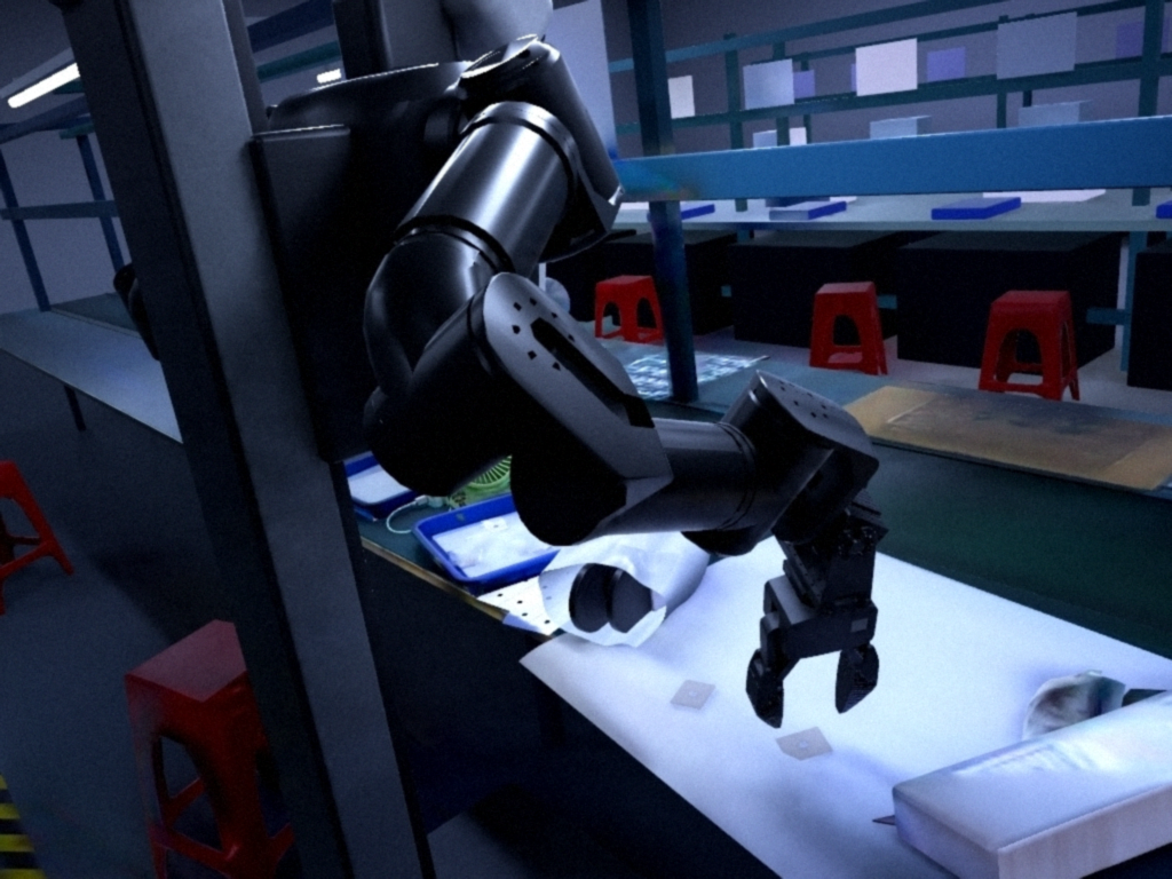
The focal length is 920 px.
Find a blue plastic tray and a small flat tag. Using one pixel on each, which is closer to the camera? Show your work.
Blue plastic tray: at (429, 529), depth: about 146.0 cm
Small flat tag: at (813, 751), depth: about 89.3 cm
Compare the depths: 89.3 < 146.0
Closer: small flat tag
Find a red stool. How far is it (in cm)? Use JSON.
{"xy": [203, 712], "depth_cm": 159.8}
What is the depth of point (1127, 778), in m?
0.735
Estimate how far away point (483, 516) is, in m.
1.496
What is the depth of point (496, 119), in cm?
63.0
